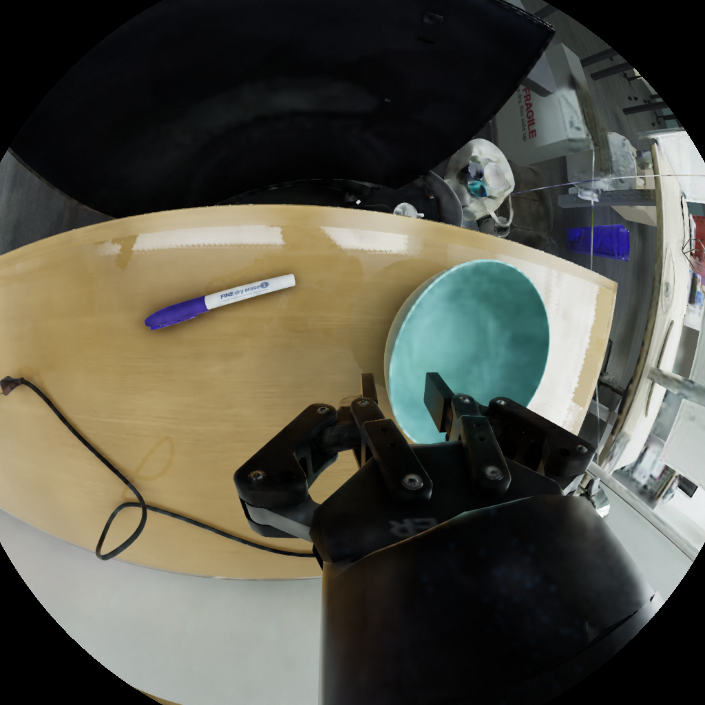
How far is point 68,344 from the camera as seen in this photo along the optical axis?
0.181 m

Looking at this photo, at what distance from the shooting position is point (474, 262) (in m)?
0.179

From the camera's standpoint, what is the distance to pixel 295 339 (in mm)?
237

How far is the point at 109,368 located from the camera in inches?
7.94

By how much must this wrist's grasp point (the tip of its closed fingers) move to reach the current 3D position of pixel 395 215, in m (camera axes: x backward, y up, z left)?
(-0.050, 0.143, -0.009)

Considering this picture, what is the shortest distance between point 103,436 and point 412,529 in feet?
1.137

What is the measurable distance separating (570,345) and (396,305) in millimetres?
298

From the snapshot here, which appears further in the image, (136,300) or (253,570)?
(253,570)

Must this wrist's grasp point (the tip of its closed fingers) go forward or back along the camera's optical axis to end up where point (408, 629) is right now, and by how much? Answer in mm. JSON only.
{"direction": "back", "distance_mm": 148}

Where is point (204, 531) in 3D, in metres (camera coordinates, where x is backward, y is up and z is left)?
(-0.286, -0.247, 0.205)

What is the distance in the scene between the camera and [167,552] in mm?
288

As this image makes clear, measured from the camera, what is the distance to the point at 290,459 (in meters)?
0.086

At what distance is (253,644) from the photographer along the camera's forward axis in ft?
0.782

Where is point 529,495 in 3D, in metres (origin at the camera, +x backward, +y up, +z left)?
(-0.065, -0.044, -0.055)

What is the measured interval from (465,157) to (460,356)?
0.948 meters

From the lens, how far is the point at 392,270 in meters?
0.237

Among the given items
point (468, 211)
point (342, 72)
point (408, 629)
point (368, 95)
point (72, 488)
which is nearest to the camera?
point (408, 629)

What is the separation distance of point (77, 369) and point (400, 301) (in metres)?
0.350

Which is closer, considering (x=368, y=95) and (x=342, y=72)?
(x=342, y=72)

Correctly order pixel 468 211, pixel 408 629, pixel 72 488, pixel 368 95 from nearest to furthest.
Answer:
1. pixel 408 629
2. pixel 368 95
3. pixel 72 488
4. pixel 468 211

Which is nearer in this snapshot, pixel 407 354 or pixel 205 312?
pixel 205 312

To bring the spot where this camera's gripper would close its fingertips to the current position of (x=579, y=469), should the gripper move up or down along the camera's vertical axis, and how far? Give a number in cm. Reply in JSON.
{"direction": "down", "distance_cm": 2.3}

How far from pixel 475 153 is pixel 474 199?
0.626 ft

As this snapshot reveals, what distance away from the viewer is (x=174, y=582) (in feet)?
1.014

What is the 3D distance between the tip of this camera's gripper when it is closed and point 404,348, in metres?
0.088

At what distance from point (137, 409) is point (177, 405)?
0.052 m

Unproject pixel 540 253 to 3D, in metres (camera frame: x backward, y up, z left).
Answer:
(-0.265, 0.120, -0.227)
